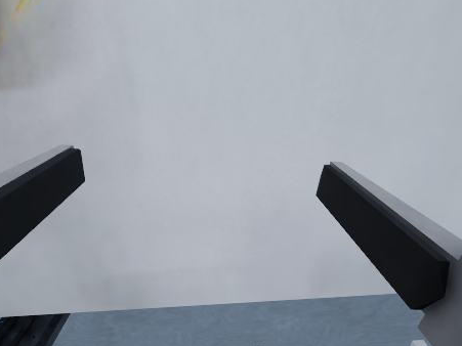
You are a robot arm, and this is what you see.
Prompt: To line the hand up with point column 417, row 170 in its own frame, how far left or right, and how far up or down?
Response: You'd move 226 millimetres right and 68 millimetres down.

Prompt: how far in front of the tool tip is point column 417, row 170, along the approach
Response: 160 millimetres or so.

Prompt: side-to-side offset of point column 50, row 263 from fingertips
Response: Should be 204 millimetres left.

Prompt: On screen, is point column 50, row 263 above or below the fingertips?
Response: In the photo, point column 50, row 263 is below the fingertips.

